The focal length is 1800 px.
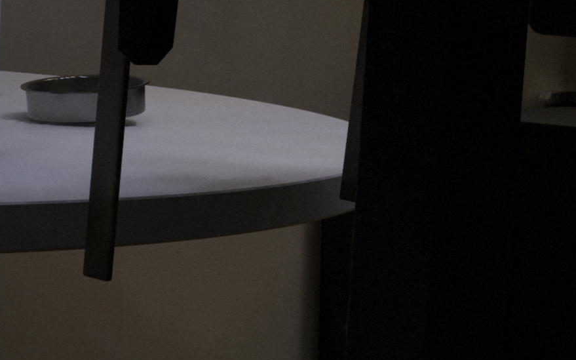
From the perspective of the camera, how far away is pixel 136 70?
2.286m

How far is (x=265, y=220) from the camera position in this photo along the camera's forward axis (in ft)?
3.341

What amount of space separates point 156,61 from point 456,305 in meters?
0.188

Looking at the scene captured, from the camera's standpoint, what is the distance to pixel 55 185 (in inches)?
37.94

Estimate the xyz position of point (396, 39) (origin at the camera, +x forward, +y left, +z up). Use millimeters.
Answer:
(864, -52, 68)

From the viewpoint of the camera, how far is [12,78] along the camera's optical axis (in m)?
1.639

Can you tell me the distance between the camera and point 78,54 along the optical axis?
219.8 cm

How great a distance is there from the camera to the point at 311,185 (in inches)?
41.60

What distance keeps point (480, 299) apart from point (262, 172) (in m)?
0.221

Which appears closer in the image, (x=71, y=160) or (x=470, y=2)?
(x=470, y=2)

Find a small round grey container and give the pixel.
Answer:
(67, 90)

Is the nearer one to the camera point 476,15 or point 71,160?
point 476,15

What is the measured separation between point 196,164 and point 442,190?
0.272 m

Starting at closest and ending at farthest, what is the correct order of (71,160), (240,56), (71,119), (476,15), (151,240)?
(476,15) < (151,240) < (71,160) < (71,119) < (240,56)

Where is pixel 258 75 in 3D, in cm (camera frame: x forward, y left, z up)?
(249.0, 4.1, 14.5)

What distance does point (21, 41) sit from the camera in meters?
2.116

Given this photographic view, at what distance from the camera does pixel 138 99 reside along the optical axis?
1287mm

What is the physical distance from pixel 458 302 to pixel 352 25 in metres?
1.801
